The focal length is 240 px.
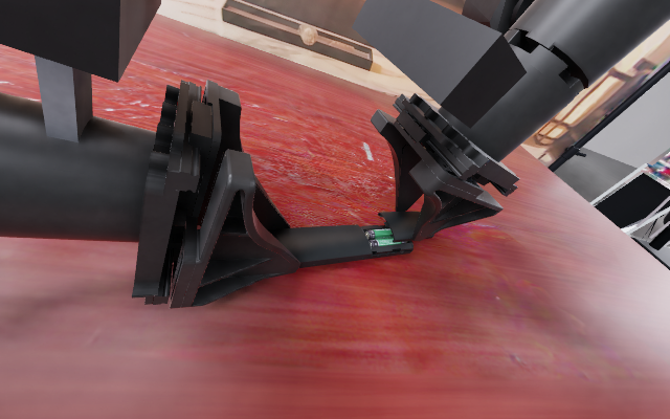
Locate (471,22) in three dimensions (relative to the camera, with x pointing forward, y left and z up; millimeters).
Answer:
(83, -47, 64)

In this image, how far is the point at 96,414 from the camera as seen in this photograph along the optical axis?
0.372 feet

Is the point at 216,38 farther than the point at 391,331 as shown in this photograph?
Yes

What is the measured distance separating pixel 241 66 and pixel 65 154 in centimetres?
48.8

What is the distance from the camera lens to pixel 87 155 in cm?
9.3

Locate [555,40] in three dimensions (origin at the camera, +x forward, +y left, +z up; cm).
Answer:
(12.3, -11.1, 8.6)

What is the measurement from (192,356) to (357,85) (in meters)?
0.694

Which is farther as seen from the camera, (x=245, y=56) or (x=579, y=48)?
(x=245, y=56)

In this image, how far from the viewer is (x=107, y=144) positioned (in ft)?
0.322

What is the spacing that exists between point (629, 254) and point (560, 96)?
539 millimetres

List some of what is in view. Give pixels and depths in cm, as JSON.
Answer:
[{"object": "black remote control", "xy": [317, 241], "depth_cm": 21.1}, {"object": "black battery cover", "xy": [404, 232], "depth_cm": 24.3}]

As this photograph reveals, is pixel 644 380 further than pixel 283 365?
Yes

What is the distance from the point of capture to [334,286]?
7.93 inches

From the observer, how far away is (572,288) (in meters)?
0.309

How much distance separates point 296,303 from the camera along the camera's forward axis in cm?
18.1

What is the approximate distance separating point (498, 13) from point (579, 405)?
30.5cm

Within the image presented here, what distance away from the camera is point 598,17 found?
114mm

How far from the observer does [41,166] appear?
8.6 centimetres
